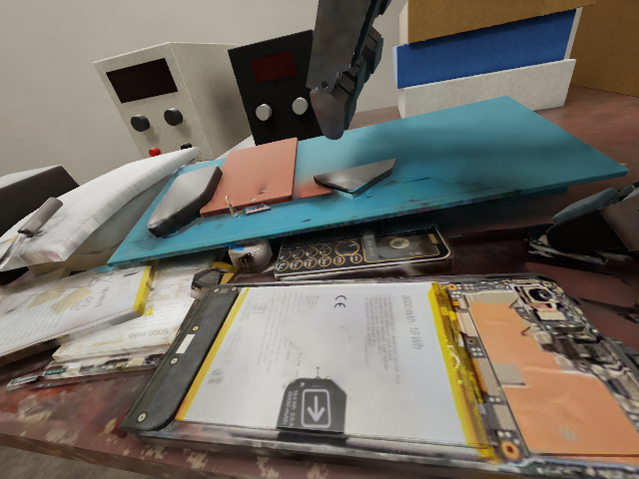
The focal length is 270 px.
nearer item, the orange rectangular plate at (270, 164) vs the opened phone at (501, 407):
the opened phone
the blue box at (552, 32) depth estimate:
12.3in
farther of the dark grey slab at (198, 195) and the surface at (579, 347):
the dark grey slab at (198, 195)
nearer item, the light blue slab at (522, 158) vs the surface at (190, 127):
the light blue slab at (522, 158)
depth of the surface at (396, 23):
24.8in
